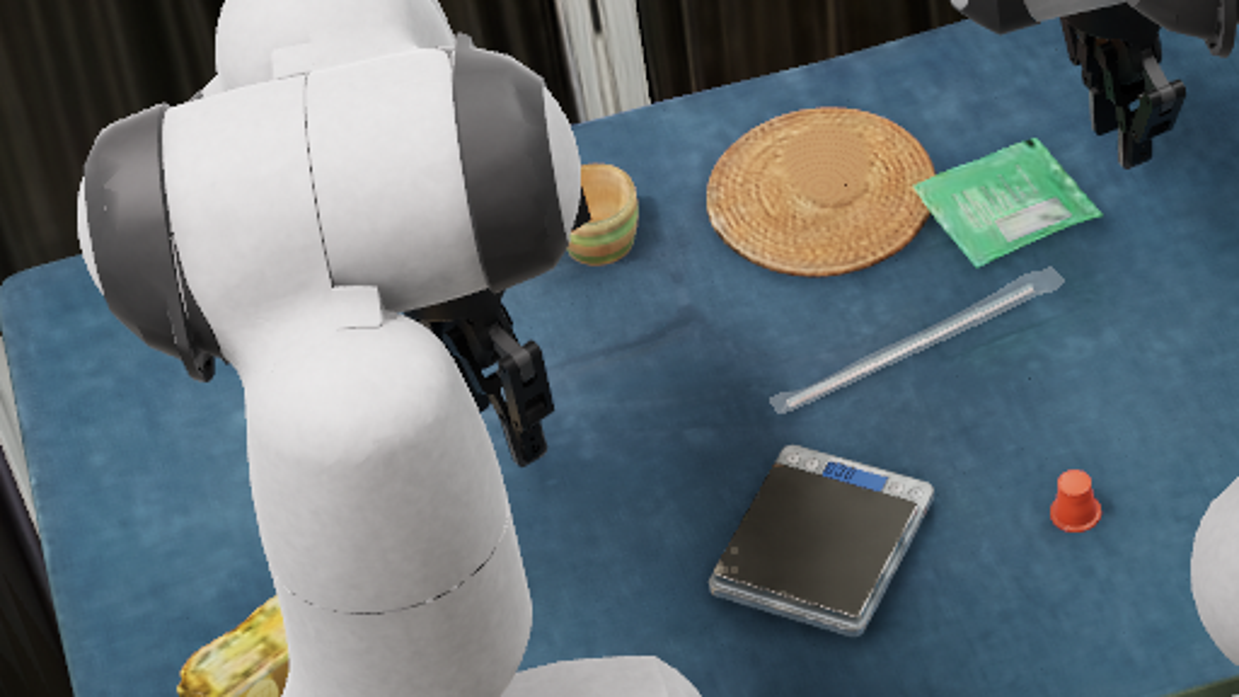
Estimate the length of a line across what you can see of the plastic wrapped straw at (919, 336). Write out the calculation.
Physical size ~ 21.5 cm
Edge pixels: (771, 405), (1058, 273)
Size in pixels = sqrt((1058 - 771)**2 + (405 - 273)**2) = 316 px
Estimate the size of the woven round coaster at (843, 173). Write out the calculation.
Physical size ~ 14.5 cm
Edge pixels: (706, 193), (918, 193)
Size in pixels = 918 - 706 = 212 px
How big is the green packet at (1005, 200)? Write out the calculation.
Physical size ~ 9.8 cm
Edge pixels: (941, 227), (1069, 174)
Size in pixels = sqrt((1069 - 941)**2 + (227 - 174)**2) = 139 px
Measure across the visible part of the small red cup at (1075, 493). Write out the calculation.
Physical size ~ 3.9 cm
Edge pixels: (1075, 469), (1075, 531)
Size in pixels = 531 - 469 = 62 px
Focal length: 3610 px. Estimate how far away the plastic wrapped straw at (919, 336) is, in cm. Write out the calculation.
Distance = focal length * physical size / size in pixels = 3610 * 21.5 / 316 = 245.6 cm
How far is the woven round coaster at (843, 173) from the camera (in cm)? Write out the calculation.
Distance = focal length * physical size / size in pixels = 3610 * 14.5 / 212 = 246.9 cm
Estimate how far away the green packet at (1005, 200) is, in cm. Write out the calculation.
Distance = focal length * physical size / size in pixels = 3610 * 9.8 / 139 = 254.5 cm
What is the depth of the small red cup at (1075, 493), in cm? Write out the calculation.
Distance = focal length * physical size / size in pixels = 3610 * 3.9 / 62 = 227.1 cm
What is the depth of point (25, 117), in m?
2.477
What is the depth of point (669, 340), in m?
2.380
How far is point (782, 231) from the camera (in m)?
2.425
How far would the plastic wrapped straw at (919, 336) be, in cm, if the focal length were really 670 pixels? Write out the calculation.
Distance = focal length * physical size / size in pixels = 670 * 21.5 / 316 = 45.6 cm
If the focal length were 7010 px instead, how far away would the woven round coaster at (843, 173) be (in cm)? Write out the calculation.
Distance = focal length * physical size / size in pixels = 7010 * 14.5 / 212 = 479.5 cm
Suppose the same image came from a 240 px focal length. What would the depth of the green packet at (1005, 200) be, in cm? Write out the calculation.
Distance = focal length * physical size / size in pixels = 240 * 9.8 / 139 = 16.9 cm
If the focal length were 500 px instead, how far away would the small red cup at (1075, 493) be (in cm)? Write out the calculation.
Distance = focal length * physical size / size in pixels = 500 * 3.9 / 62 = 31.5 cm
